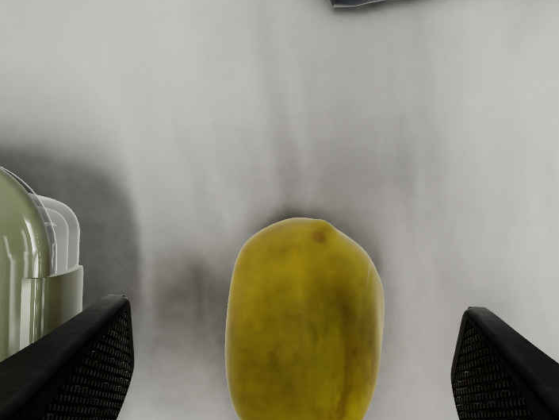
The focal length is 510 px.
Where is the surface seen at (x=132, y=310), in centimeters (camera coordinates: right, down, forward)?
(-5.1, 3.5, 17.8)

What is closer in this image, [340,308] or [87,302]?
[340,308]

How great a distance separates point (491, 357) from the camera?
9.7cm

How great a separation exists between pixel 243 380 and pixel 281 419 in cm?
1.4

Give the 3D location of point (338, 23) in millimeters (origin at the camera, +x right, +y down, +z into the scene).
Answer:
(20, -62, 169)

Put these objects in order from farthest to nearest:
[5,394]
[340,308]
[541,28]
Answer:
[541,28] > [340,308] > [5,394]

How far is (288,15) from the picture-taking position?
17.0cm

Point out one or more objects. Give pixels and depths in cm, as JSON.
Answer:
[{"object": "yellow fruit", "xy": [315, 282], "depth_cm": 12.8}]

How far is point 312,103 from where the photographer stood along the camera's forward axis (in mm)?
171

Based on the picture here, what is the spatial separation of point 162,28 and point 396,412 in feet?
0.506

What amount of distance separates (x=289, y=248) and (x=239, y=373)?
36 mm

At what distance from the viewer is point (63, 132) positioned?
176mm

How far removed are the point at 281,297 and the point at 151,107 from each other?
8.4cm

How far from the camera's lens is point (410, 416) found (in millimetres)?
175

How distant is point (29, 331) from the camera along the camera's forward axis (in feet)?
0.402

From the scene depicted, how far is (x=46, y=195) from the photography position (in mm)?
177

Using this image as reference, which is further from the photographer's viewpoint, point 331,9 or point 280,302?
point 331,9

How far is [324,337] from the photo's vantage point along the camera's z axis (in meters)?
0.128
